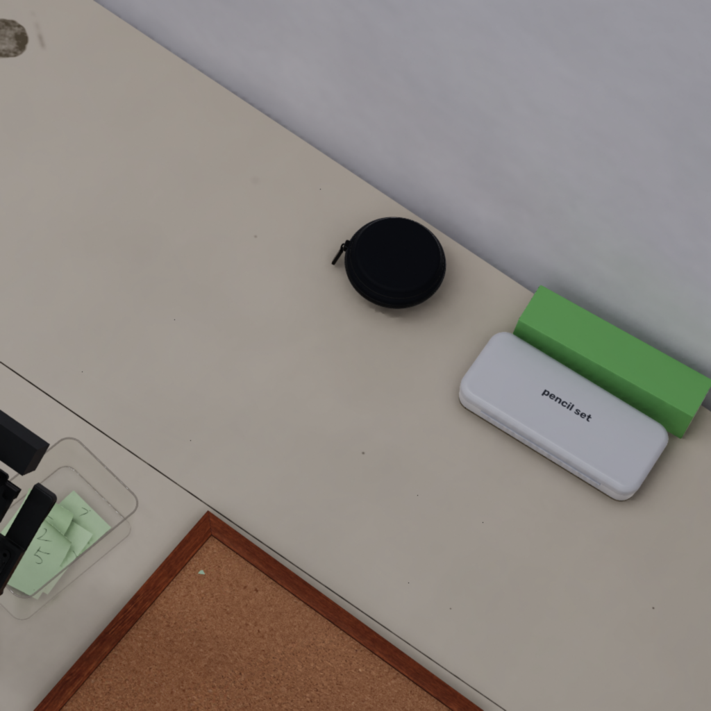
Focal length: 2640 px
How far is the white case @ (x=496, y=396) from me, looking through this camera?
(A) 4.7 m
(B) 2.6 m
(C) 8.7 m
B
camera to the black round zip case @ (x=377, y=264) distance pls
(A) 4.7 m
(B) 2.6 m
B
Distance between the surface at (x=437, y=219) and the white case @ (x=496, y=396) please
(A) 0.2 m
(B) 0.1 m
A
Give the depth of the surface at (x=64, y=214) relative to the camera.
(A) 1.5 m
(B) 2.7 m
B
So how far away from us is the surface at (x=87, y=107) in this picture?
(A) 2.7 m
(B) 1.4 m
A
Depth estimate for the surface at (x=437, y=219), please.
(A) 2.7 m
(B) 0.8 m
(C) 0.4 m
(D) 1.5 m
A
